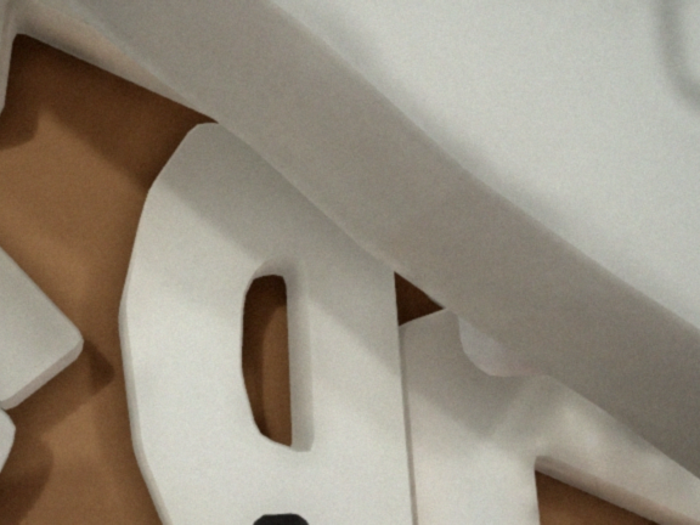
### How far is point column 77, row 351 from the end of the gripper fingers?
43mm

### In the wrist camera image, what side-to-side and up-down translation aligns the tool tip with point column 20, row 314?
32mm to the left, 6mm up

### How far does point column 692, row 476 sit to either side of the jaws?
54mm to the right

### how far forward along the tool axis is point column 692, row 476 relative to the finger tips
33mm

